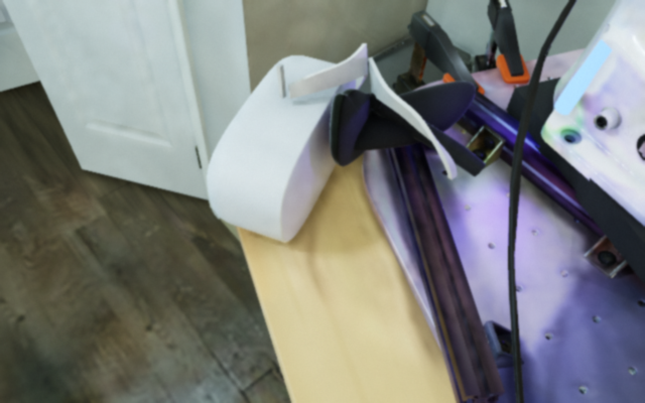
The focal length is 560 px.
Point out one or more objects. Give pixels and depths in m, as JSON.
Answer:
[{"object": "white headset", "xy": [271, 182], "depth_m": 0.389}]

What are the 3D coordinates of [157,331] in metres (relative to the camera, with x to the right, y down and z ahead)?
(-0.453, 0.359, 1.530)

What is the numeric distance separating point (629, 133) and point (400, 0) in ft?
3.164

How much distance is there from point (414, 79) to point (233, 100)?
0.675 m

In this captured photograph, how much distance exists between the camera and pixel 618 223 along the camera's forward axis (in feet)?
1.343

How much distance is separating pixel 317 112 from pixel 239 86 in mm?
784

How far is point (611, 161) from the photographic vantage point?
16.81 inches

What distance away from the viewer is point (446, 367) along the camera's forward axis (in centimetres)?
37.6

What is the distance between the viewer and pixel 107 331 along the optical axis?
1526mm

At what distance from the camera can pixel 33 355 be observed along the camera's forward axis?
1479 millimetres

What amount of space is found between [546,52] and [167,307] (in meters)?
1.370

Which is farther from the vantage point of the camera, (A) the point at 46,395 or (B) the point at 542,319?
(A) the point at 46,395

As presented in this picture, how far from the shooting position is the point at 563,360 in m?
0.384

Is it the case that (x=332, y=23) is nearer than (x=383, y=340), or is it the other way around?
(x=383, y=340)

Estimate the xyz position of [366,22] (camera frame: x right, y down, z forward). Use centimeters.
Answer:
(9.8, -40.0, 124.7)

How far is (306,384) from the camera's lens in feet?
1.245

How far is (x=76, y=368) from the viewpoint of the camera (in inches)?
57.53

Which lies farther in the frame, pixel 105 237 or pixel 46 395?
pixel 105 237
